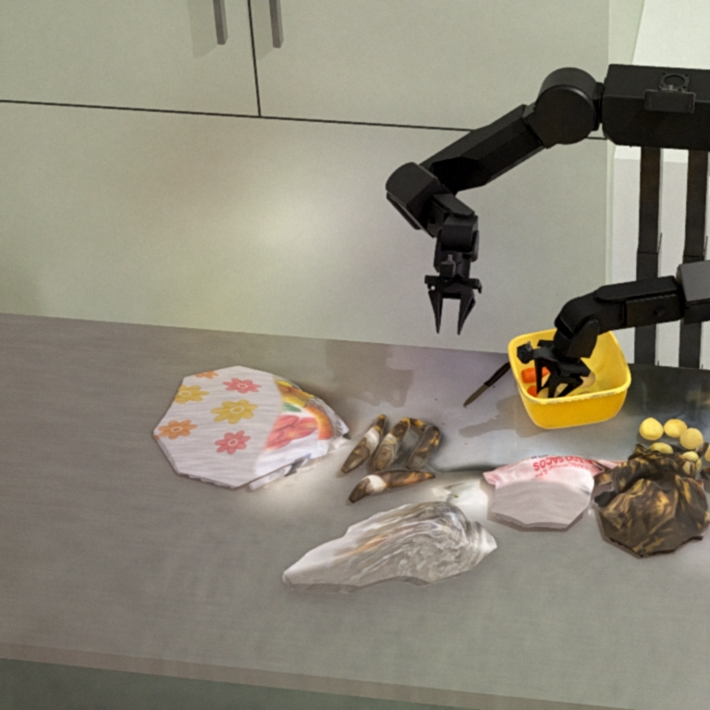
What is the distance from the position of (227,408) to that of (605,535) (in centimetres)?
77.9

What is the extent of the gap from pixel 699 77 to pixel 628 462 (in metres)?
0.777

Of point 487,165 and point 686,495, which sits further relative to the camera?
point 487,165

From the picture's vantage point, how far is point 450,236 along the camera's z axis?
449.4 cm

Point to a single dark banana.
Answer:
[397, 478]

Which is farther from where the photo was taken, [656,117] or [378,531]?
[656,117]

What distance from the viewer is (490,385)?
15.163ft

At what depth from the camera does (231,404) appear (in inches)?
180.22

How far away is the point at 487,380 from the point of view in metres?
4.629

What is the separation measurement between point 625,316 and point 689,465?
0.300m

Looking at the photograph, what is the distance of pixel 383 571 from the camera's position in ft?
13.672

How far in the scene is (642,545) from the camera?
13.928 ft

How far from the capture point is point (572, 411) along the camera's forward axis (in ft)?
14.666

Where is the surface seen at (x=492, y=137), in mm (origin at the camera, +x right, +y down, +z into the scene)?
(266, -423, 4678)

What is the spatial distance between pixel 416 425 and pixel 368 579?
46.0cm

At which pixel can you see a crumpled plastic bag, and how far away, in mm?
(363, 551), 4227 mm

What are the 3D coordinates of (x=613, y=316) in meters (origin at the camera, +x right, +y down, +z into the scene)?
(0.474, -0.070, 4.419)

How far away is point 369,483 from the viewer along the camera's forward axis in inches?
172.80
